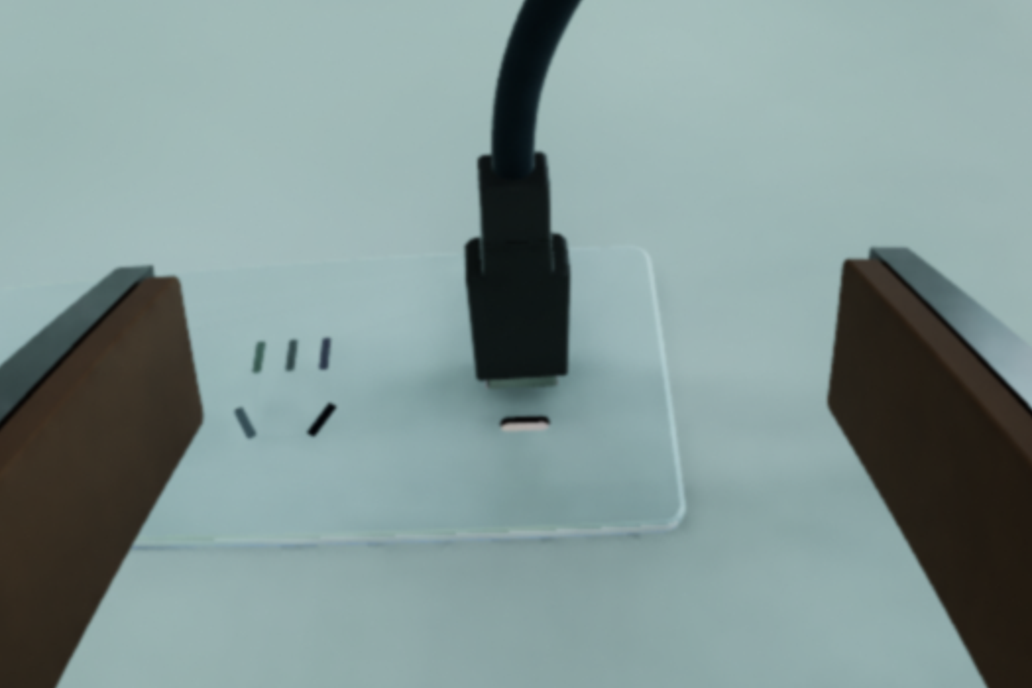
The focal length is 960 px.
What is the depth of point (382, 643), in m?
0.14
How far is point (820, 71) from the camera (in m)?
0.22
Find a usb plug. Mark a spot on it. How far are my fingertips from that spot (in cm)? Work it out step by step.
Where the fingertips would meet: pixel (511, 337), depth ≈ 8.6 cm
Usb plug: pixel (516, 246), depth ≈ 13.5 cm
Forward = object depth - fingertip depth = 13.5 - 8.6 = 4.9 cm
Right of the fingertips ≈ 0.0 cm
Down from the fingertips ≈ -1.7 cm
Total distance = sqrt(forward^2 + right^2 + down^2) = sqrt(4.9^2 + 0.0^2 + (-1.7)^2) = 5.2 cm
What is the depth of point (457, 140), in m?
0.21
